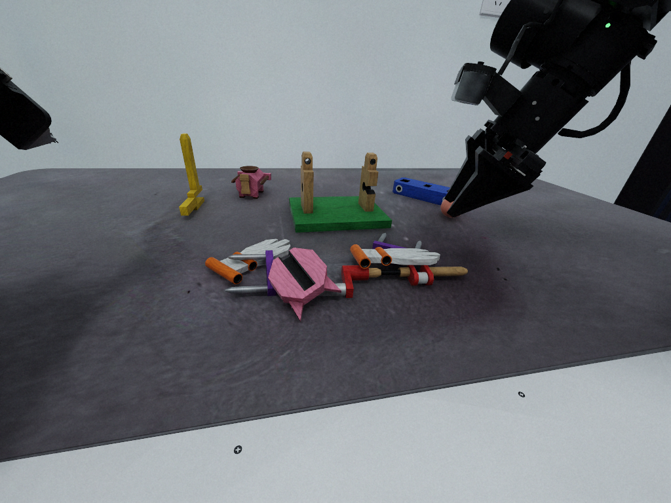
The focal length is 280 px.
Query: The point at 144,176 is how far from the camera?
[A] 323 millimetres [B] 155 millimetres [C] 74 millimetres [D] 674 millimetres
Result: D
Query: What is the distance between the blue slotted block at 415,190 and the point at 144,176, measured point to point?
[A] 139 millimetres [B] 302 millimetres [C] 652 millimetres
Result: C
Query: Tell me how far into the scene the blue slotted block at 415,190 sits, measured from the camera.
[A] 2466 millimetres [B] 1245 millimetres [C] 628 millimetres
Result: C
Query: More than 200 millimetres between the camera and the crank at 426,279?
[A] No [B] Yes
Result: B
